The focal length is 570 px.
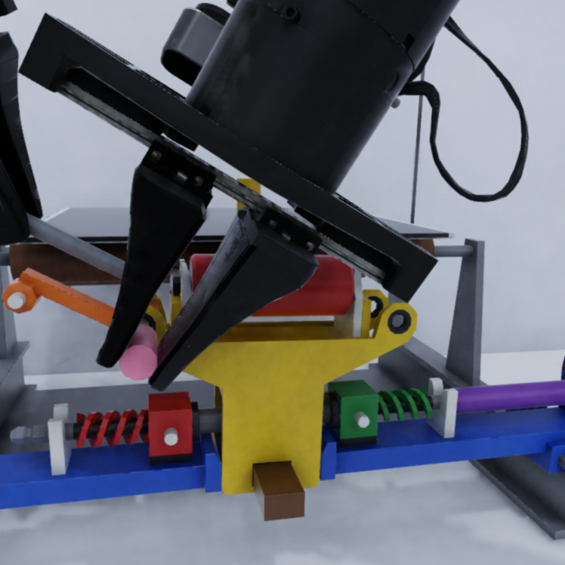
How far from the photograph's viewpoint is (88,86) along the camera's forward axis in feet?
0.57

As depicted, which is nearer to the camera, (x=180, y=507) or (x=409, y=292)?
(x=409, y=292)

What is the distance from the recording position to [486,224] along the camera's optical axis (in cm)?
60.2

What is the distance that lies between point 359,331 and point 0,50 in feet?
0.62

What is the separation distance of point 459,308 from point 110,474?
27.3 centimetres

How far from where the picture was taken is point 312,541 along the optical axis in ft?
1.00

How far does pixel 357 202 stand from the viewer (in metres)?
0.57

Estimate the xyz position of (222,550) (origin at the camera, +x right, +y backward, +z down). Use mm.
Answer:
(-32, -295, 141)

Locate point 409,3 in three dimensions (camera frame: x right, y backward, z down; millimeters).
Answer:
(35, -157, -76)

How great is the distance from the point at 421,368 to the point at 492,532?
0.18m

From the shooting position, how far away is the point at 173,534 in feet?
1.01

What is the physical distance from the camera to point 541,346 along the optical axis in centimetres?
64.5

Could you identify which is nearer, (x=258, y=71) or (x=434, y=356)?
(x=258, y=71)

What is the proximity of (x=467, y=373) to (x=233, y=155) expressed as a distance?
30.6 cm

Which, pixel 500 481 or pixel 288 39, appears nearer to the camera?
pixel 288 39

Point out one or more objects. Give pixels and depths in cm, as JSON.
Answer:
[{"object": "brown rectangular block", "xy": [283, 485], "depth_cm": 24.9}, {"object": "yellow bracket", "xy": [275, 378], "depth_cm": 26.3}]

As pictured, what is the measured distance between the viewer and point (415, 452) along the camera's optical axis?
291 mm

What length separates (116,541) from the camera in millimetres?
301
